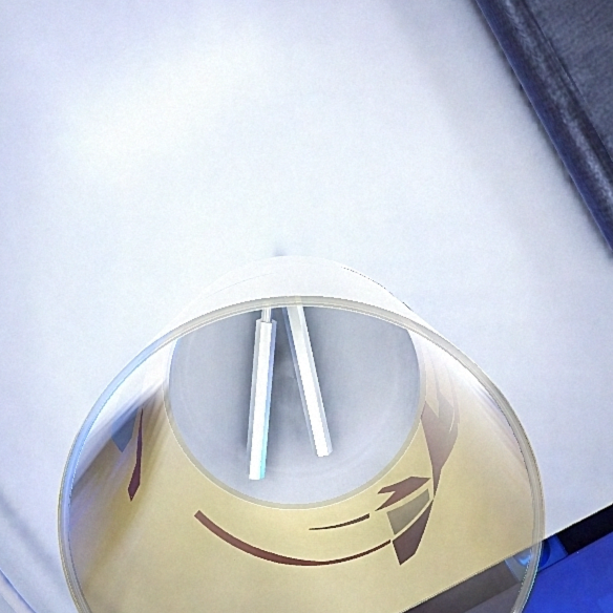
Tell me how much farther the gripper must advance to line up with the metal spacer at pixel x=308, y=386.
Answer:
0.102 m
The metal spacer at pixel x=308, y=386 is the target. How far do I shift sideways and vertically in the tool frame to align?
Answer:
right by 0.007 m; down by 0.019 m
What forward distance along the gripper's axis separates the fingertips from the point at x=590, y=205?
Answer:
0.110 m
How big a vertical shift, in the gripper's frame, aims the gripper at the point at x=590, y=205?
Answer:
up by 0.030 m
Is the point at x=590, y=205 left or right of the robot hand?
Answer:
right
